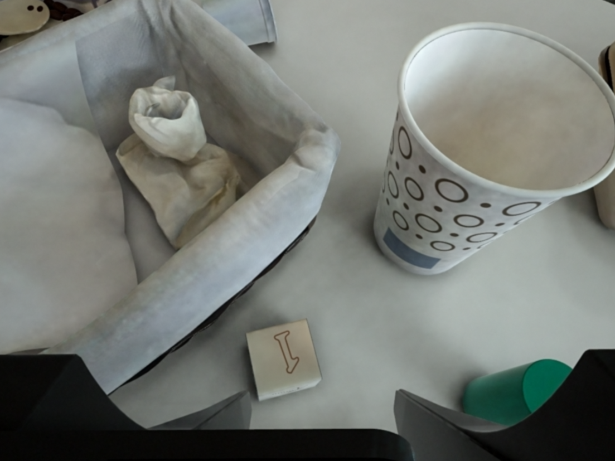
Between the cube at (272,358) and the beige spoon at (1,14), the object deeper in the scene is the beige spoon.
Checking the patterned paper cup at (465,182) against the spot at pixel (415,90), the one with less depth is the patterned paper cup at (465,182).
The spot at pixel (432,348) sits 231 millimetres from the camera.
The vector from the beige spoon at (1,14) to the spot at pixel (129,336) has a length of 302 millimetres.
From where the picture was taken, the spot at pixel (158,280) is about 148 millimetres away.
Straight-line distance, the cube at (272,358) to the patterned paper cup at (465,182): 115 millimetres.
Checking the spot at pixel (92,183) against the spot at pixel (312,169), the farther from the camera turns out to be the spot at pixel (92,183).
